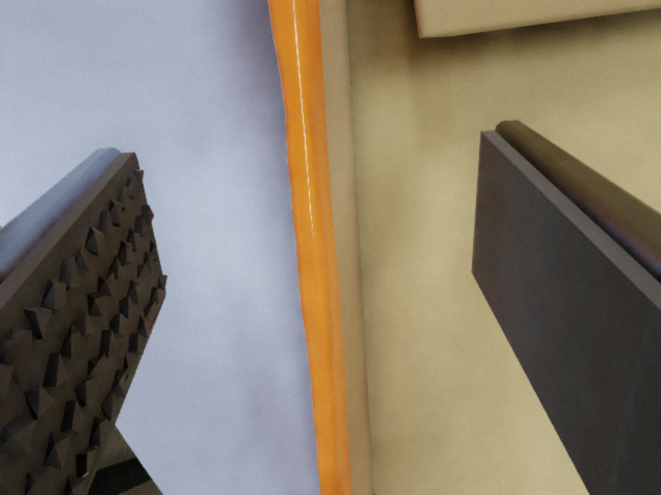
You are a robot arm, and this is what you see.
**Question:** Which one is more in the foreground, the spot at pixel (155, 21) or the spot at pixel (515, 492)? Reply in plain English.
**Answer:** That would be the spot at pixel (155, 21).

**Question:** What's the camera depth reading for the spot at pixel (114, 479)? Reply in plain English.
**Answer:** The spot at pixel (114, 479) sits about 100.7 cm away.

**Question:** I wonder if the spot at pixel (307, 80) is further away from the camera than the spot at pixel (216, 185). (Y/N)
**Answer:** N

**Question:** From where this photo was taken, how far away is the spot at pixel (144, 356)? Reply in plain English.
**Answer:** 15.2 cm, roughly.

**Question:** What depth would a depth sensor at the camera report for the spot at pixel (177, 130)? Reply in plain English.
**Answer:** It's 12.5 cm away.

**Question:** The spot at pixel (114, 479) from the spot at pixel (307, 80), distance? Reply in plain English.
**Answer:** 108.5 cm

**Question:** Work out how far the spot at pixel (144, 356) is from the spot at pixel (155, 21). Reply in plain English.
**Answer:** Best guess: 8.4 cm.

